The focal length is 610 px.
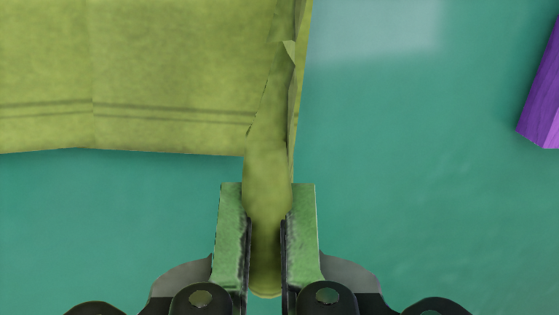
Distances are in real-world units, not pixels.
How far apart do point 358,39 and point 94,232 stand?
0.440ft

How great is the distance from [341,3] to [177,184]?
0.099 metres

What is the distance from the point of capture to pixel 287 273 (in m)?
0.125

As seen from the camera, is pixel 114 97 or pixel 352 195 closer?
pixel 114 97

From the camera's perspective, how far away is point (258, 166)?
0.144m

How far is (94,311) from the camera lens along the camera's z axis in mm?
113

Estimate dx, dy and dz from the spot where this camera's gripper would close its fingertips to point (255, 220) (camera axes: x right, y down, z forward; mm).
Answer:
(-2, -2, -19)

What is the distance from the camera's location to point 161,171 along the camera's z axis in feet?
0.813

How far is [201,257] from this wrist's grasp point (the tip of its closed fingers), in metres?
0.122

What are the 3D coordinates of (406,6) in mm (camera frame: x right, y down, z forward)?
(52, -62, 253)

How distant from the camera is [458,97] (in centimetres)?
28.5

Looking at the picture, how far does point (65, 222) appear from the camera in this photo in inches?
9.57

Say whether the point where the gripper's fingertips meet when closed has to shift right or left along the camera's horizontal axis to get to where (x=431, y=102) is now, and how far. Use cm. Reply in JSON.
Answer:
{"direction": "right", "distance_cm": 7.3}

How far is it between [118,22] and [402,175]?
0.154m

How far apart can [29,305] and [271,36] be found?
0.573 ft

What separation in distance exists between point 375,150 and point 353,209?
0.032 metres

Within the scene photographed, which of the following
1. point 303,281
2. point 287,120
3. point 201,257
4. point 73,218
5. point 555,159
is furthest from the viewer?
point 555,159

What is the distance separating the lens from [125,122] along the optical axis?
0.735 ft

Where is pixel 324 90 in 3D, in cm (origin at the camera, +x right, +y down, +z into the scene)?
(1.9, -2.8, 25.7)

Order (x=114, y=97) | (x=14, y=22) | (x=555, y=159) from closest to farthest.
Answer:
(x=14, y=22)
(x=114, y=97)
(x=555, y=159)

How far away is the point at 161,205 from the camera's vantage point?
255 millimetres

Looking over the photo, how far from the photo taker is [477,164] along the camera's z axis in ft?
1.015

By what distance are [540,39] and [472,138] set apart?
2.17 inches

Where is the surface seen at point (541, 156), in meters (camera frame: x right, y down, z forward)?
(0.138, -0.001, 0.323)

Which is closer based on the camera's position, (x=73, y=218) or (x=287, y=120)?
(x=287, y=120)

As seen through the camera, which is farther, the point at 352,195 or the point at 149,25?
the point at 352,195

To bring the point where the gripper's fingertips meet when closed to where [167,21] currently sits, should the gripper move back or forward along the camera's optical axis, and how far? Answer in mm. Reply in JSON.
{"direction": "forward", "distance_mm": 47}
